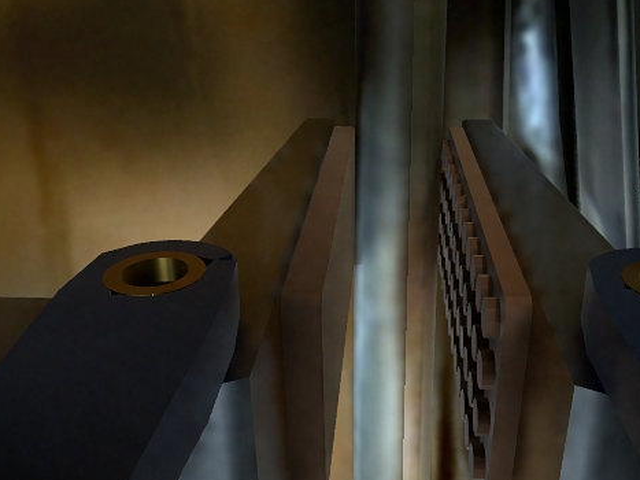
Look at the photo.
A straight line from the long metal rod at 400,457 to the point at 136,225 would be 8 centimeters long.
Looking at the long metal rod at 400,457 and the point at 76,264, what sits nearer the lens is the long metal rod at 400,457.
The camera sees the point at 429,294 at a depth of 10 centimeters.
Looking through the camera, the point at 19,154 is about 15 centimeters away.
